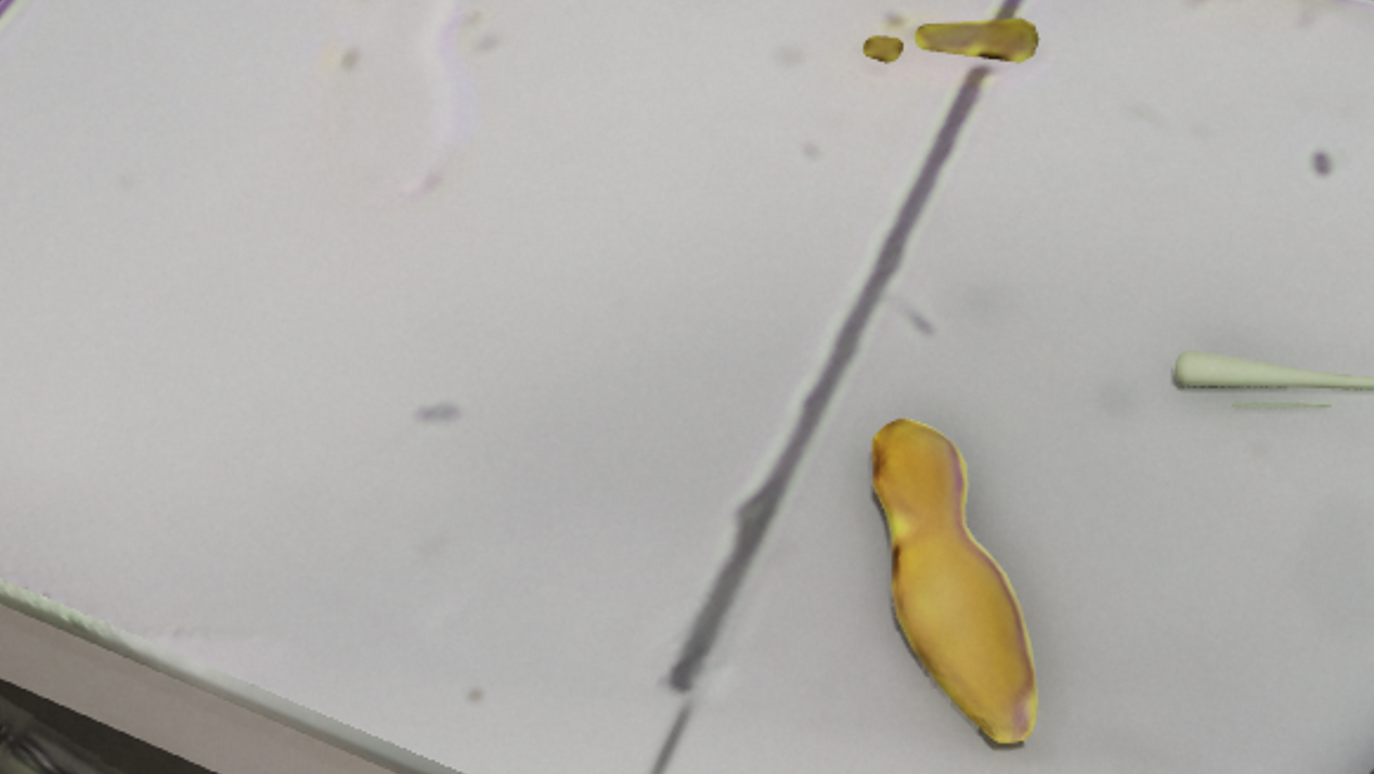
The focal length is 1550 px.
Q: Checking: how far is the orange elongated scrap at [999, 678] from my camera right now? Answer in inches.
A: 8.1
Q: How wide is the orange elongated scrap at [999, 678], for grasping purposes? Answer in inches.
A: 0.6
